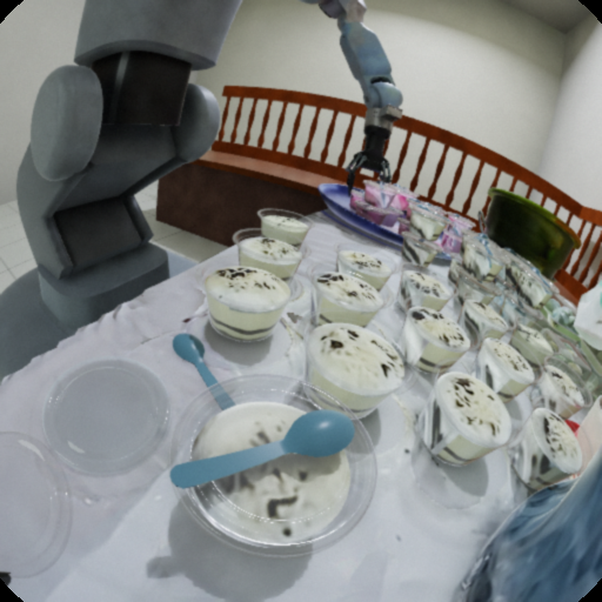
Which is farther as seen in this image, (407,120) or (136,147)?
(407,120)

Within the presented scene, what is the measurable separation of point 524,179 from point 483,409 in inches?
65.27

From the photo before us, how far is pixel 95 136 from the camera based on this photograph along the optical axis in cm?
20.8

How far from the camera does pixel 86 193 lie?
1.097 feet

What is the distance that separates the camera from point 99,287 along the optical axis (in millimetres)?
357

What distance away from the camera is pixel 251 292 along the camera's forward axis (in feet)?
0.63

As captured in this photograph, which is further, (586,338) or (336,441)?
(586,338)

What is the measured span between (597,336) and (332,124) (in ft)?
5.31

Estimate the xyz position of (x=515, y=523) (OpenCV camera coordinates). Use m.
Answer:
(0.122, 0.127, 0.090)

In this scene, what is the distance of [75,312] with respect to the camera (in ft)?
1.10

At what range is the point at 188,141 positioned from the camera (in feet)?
1.18

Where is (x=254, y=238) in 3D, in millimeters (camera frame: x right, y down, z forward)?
(-50, -68, 296)

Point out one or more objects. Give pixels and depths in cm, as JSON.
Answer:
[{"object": "open dessert cup", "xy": [232, 286], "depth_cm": 19.3}]

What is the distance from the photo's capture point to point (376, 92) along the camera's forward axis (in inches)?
21.93

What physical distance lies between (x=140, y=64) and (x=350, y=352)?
371 millimetres

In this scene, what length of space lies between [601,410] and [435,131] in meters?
1.55

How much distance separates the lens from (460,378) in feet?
0.56

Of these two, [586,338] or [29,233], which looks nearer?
[586,338]
